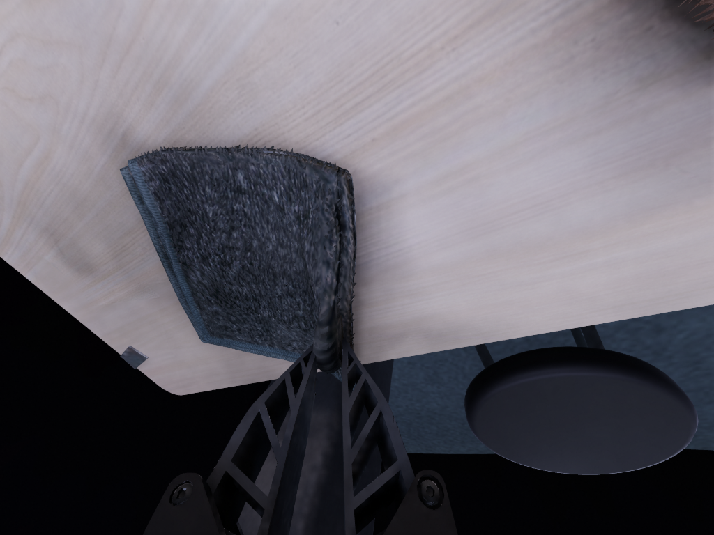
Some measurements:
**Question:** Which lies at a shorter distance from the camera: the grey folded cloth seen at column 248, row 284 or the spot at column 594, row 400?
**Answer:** grey folded cloth seen at column 248, row 284

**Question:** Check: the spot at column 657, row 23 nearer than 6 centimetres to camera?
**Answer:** No.

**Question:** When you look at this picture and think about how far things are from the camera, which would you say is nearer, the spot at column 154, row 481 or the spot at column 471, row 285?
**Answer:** spot at column 471, row 285

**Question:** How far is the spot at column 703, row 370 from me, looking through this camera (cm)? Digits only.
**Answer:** 79.2

